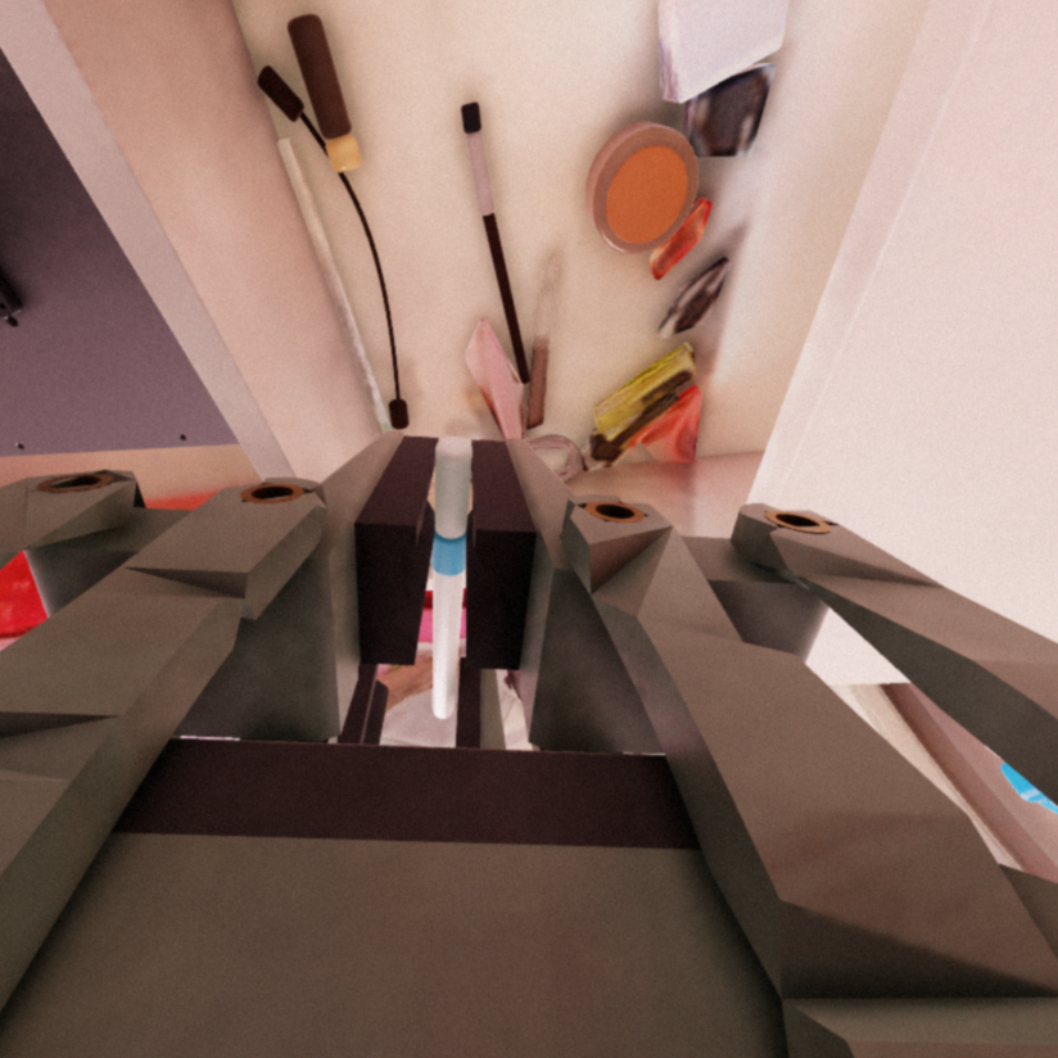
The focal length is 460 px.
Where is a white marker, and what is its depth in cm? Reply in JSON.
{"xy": [455, 548], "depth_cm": 10.5}
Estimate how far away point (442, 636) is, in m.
0.13
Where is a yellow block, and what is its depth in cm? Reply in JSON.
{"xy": [627, 399], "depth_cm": 27.6}
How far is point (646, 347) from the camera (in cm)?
26.6
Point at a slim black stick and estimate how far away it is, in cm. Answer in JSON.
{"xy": [480, 159], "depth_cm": 20.1}
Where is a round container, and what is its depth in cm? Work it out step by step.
Pixel: (668, 136)
Edges: (589, 171), (691, 206)
Apparent span = √((691 − 589)² + (206 − 171)²) = 108 px
Physical span ≈ 4.6 cm
Distance = focal length × physical span ÷ apparent span = 460 × 4.6 ÷ 108 = 19.6 cm
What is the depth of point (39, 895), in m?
0.02
